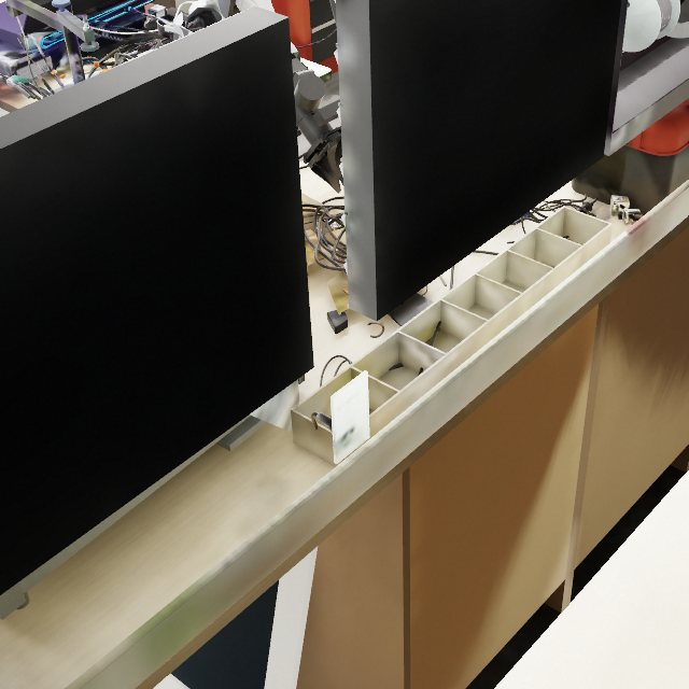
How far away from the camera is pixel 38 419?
1.14 m

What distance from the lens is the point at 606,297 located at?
7.033 feet

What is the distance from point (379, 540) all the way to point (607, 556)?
1070 mm

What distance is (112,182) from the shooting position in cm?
109.8

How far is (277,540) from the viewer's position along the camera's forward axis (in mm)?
1561

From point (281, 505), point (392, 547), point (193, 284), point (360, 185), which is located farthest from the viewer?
point (392, 547)

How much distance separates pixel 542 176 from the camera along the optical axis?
5.778 feet

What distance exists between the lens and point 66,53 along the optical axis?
299.8cm

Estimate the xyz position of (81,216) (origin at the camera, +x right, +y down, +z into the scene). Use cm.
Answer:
(-25.1, -12.2, 108.5)

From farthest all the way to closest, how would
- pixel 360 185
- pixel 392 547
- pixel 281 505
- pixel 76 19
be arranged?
1. pixel 76 19
2. pixel 392 547
3. pixel 281 505
4. pixel 360 185

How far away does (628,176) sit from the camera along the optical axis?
225.0 centimetres

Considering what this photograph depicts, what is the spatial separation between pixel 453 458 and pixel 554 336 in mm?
316

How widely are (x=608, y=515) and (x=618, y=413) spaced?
1.088 ft

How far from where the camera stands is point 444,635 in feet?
7.13

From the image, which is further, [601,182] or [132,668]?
[601,182]

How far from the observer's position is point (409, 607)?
6.572ft

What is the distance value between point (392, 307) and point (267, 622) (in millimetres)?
846

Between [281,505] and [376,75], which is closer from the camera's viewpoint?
[376,75]

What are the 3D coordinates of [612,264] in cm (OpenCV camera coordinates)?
(48.9, -14.7, 207.9)

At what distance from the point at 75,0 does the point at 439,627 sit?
1.84 metres

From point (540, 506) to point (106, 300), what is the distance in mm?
1366

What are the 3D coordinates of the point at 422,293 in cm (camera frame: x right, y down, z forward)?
(14.4, -9.5, 210.3)

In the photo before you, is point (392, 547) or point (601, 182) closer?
point (392, 547)
